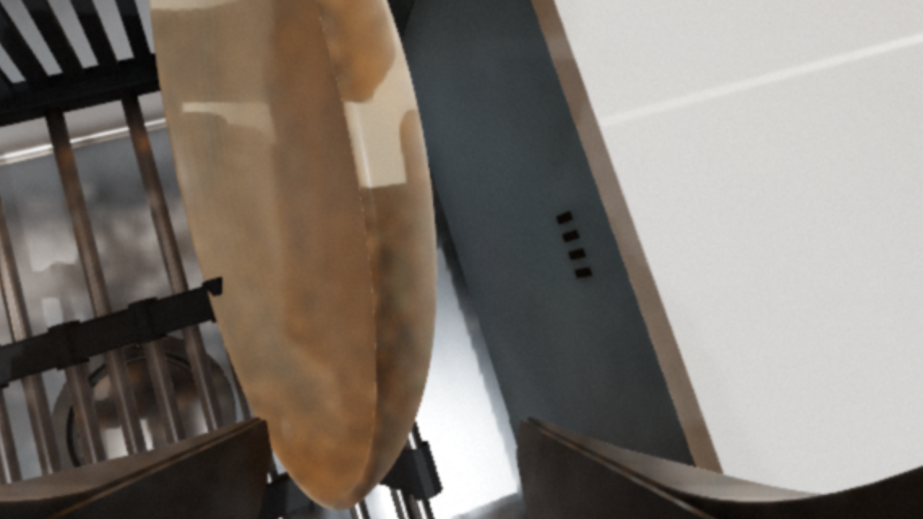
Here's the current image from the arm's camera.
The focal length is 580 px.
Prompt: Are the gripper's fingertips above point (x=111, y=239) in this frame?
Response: No

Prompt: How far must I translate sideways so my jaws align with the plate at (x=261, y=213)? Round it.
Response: Left by 5 cm

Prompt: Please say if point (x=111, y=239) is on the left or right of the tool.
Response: Left

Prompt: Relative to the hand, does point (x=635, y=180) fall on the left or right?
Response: Right

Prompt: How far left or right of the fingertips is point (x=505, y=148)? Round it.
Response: Right by 5 cm

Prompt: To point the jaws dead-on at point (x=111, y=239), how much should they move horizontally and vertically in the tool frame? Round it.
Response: Left by 19 cm and down by 10 cm

